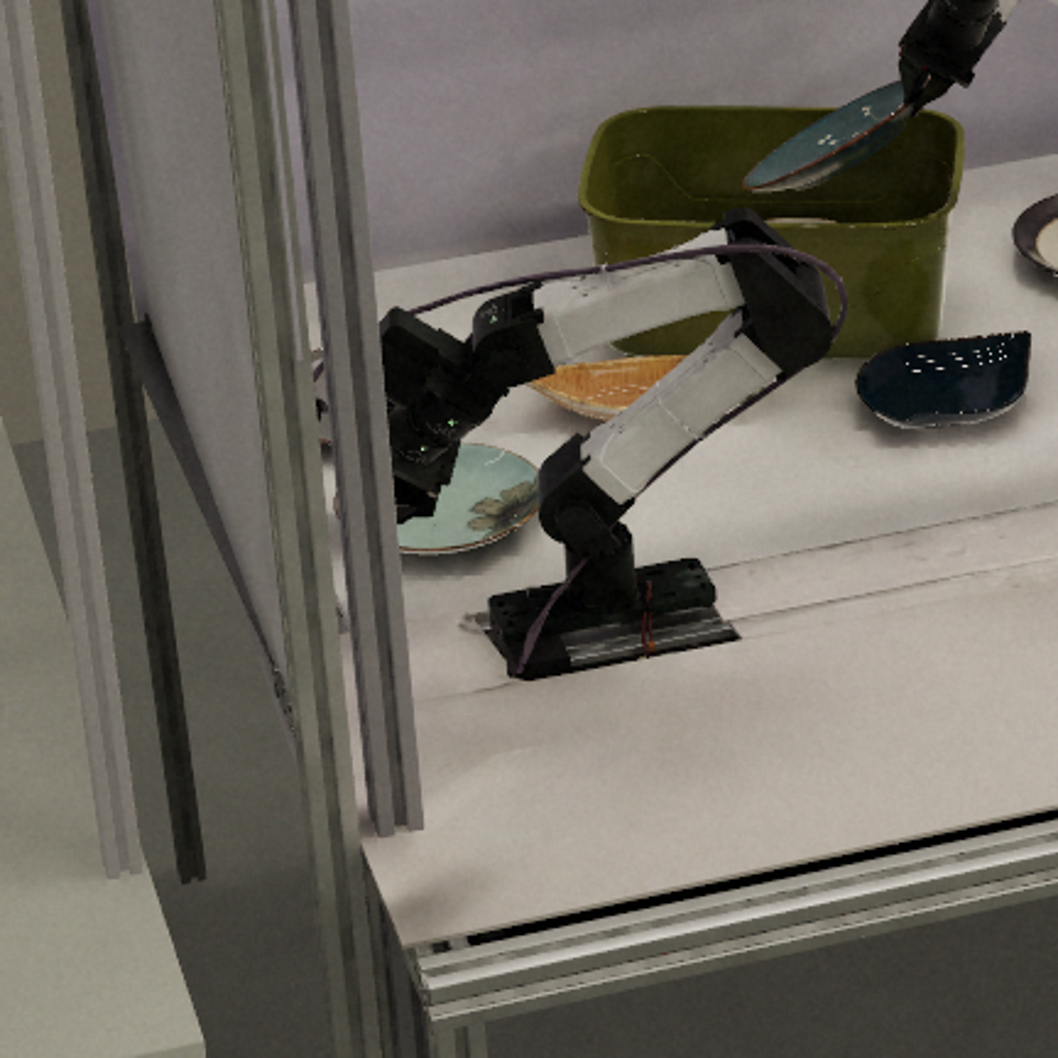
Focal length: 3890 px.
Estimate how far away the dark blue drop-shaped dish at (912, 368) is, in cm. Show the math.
Physical size ≈ 17.3 cm
Opposite edges: (857, 392), (1028, 374)
Size in the image = √((1028 − 857)² + (392 − 374)²) = 172 px
Distance from the camera = focal length × physical size ÷ size in the image = 3890 × 17.3 ÷ 172 = 391.3 cm
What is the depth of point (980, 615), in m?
3.50
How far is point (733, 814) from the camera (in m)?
3.25
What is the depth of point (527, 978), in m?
3.10
